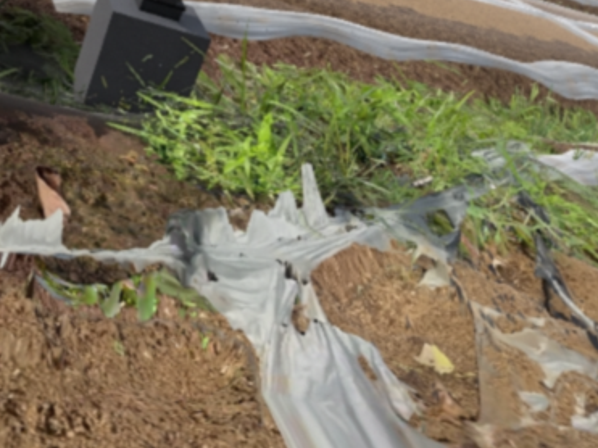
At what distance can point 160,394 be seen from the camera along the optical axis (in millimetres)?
621

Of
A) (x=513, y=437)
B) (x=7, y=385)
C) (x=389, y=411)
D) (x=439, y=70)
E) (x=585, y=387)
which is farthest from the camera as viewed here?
(x=439, y=70)

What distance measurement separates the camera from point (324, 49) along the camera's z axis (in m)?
1.897

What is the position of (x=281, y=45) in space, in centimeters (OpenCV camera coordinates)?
(-3.8, -38.4, 180.8)

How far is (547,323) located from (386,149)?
17.60 inches

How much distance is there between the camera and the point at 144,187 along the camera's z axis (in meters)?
0.855

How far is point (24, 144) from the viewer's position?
84.1cm

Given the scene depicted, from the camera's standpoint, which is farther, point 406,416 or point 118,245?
point 118,245

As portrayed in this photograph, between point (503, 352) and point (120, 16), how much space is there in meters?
0.627

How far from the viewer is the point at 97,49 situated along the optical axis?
1.107 m

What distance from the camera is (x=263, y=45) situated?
69.75 inches

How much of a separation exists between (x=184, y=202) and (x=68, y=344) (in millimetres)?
271

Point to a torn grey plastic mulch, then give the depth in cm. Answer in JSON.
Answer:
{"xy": [323, 419], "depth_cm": 61.7}

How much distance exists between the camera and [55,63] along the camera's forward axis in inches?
52.77

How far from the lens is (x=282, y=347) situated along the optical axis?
0.670 m

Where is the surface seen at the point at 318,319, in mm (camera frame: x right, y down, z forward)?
(16, 81, 731)

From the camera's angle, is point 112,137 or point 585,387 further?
point 112,137

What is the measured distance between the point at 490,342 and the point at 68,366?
0.415 meters
